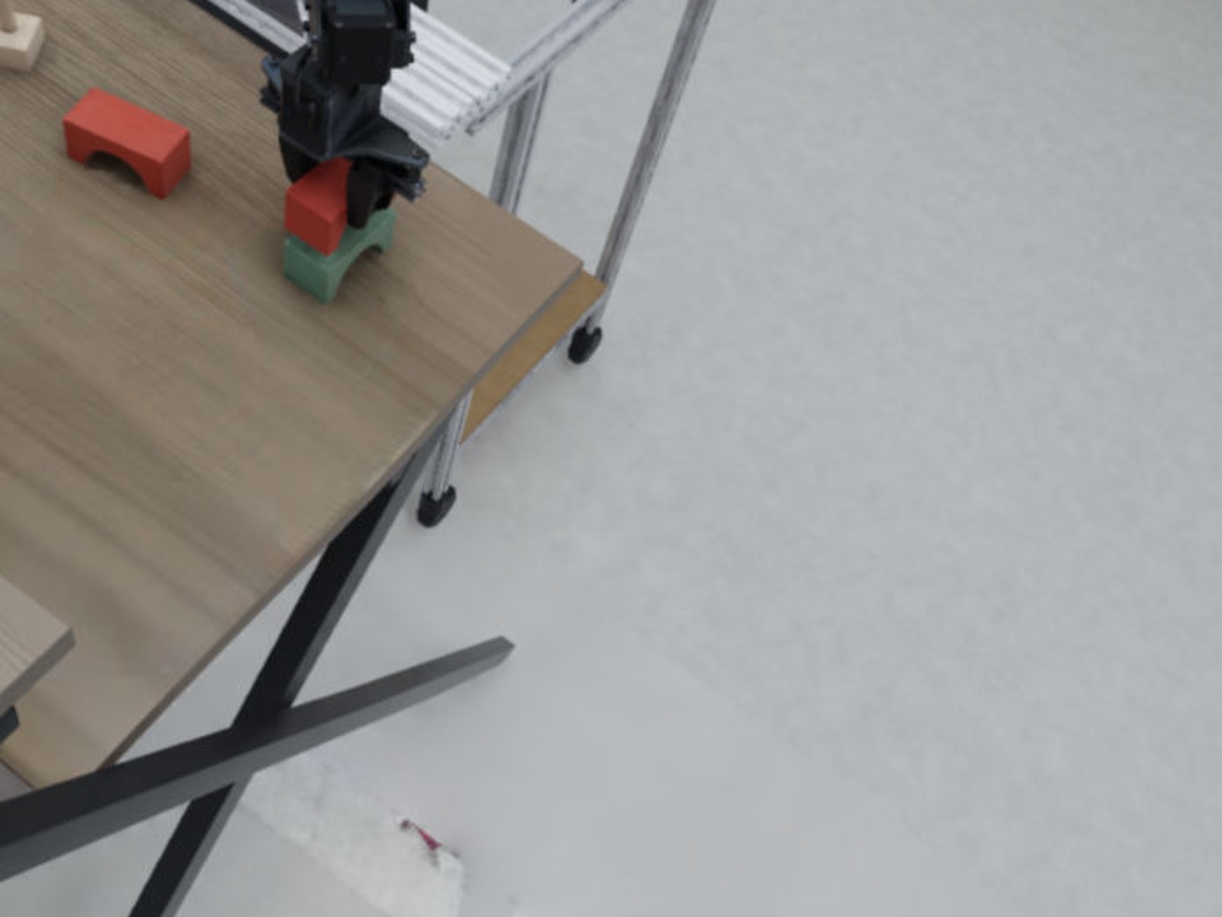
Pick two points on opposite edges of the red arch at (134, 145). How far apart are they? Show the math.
Actual size ~ 7.0 cm
Opposite edges: (66, 115), (187, 169)
Size in pixels = sqrt((187 - 66)**2 + (169 - 115)**2) = 133 px
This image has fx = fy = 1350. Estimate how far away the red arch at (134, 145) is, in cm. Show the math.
Depth = focal length * actual size / size in pixels = 1350 * 7.0 / 133 = 71.1 cm
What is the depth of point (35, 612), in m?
0.478
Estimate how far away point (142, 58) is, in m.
0.819
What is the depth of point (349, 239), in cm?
73.5
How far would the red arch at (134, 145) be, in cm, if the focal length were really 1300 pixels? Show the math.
Depth = focal length * actual size / size in pixels = 1300 * 7.0 / 133 = 68.4 cm
